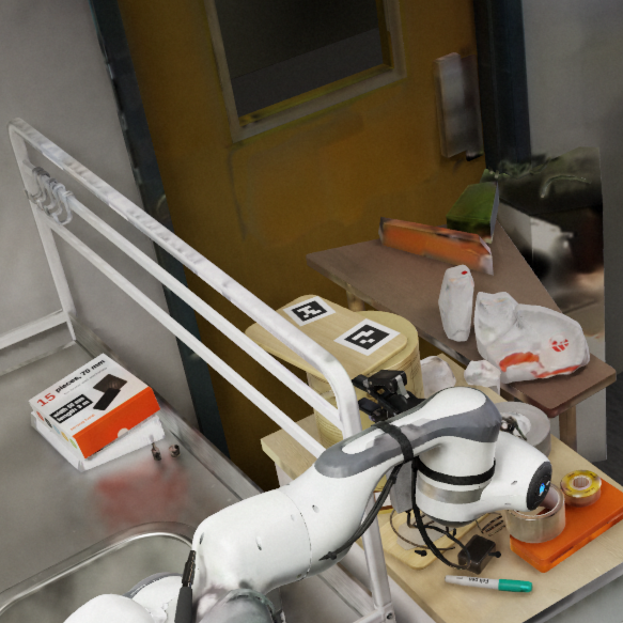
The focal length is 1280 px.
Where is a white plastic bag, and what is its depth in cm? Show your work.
Pixel: (554, 337)
Edges: (476, 339), (589, 358)
Span in pixels = √((589 - 476)² + (358 - 339)²) = 115 px
Physical span ≈ 22.8 cm
Depth = focal length · physical span / span in pixels = 1280 · 22.8 / 115 = 253.8 cm
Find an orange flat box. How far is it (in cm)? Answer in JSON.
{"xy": [613, 508], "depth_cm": 202.0}
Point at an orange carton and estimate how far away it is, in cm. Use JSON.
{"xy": [462, 254], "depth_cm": 281.0}
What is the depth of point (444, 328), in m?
2.616
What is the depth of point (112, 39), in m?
2.411
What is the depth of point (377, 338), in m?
1.981
